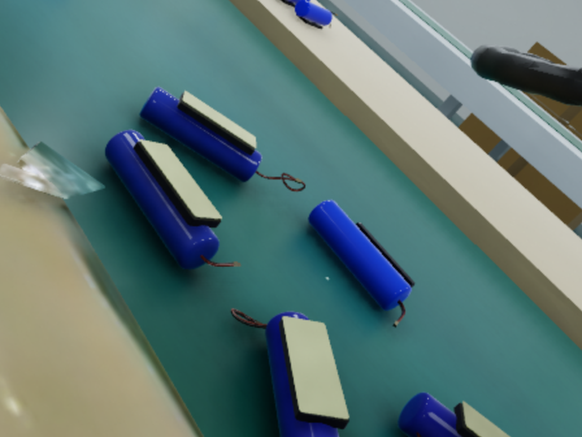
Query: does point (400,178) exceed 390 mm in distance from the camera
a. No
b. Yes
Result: b. Yes
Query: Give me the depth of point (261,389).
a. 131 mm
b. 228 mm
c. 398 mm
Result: b. 228 mm
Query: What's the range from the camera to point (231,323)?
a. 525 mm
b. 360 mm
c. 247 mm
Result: c. 247 mm
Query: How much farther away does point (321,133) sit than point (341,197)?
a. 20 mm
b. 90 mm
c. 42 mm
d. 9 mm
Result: b. 90 mm
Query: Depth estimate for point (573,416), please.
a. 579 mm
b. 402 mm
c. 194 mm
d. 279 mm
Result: b. 402 mm
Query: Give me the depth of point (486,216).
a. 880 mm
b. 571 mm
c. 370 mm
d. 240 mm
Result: b. 571 mm
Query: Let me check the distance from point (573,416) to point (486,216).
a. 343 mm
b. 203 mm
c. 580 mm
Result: b. 203 mm
